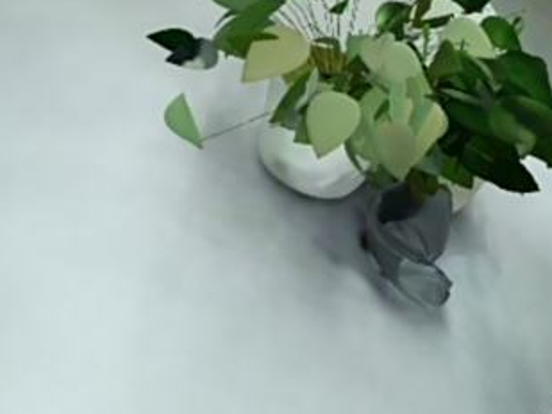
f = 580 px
Prompt: I'd like to know the distance between point column 533, row 124 and point column 301, row 45. Measure in centimeters. Roughly is fine. Format: JSON
Response: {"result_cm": 23}

Prompt: How far does the camera sit from the green plant at pixel column 347, row 106? Measure in centimeters. Roughly is fine. Format: JSON
Response: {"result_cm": 46}

Prompt: From the green plant at pixel column 347, row 106, how far is point column 322, row 118? Measure in centimeters. Roughly is fine. Format: JSON
Response: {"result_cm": 2}

Prompt: How far does the camera sit from point column 322, row 118? Measure in centimeters. Roughly is fine. Format: JSON
Response: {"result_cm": 47}

Prompt: Distance between point column 518, row 140 and point column 476, row 116 please
Measure in centimeters. Roughly is fine. Format: JSON
Response: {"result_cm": 5}

